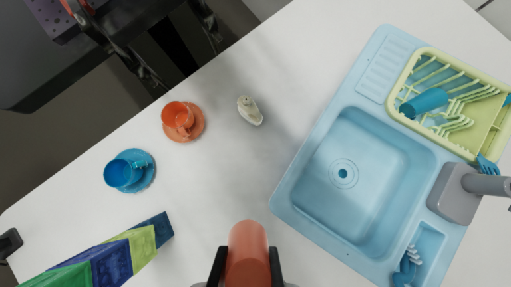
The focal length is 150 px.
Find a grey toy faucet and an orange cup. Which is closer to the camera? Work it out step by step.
Grey toy faucet: at (450, 194), depth: about 21.2 cm
Orange cup: at (173, 118), depth: about 34.2 cm
Compare the depths: 21.2 < 34.2
Closer to the camera: grey toy faucet
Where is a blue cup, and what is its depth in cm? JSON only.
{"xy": [438, 98], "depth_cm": 26.1}
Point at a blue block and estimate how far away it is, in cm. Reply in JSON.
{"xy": [106, 274], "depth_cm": 18.6}
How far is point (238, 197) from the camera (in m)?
0.327
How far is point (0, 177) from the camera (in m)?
1.008
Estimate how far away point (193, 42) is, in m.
0.887
